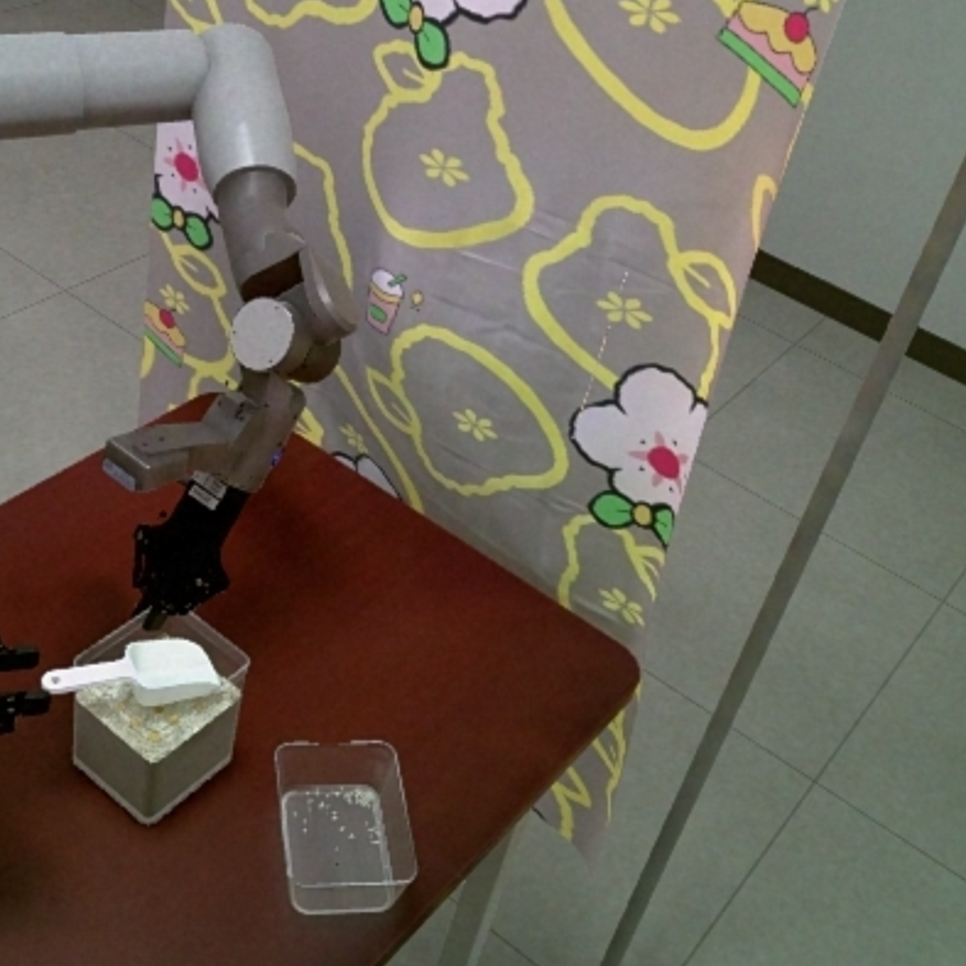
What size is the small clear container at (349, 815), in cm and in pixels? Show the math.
Real size ≈ 14.2 cm
Edge pixels: (338, 743), (355, 911)
Size in pixels = √((355 - 338)² + (911 - 743)²) = 169 px
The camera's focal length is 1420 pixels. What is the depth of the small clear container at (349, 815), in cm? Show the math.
Depth = focal length · real size / size in pixels = 1420 · 14.2 / 169 = 119.3 cm
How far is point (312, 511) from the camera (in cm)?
152.1
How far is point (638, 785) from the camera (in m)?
2.248
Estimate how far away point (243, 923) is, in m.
1.123
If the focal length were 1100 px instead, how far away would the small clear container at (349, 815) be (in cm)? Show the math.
Depth = focal length · real size / size in pixels = 1100 · 14.2 / 169 = 92.4 cm
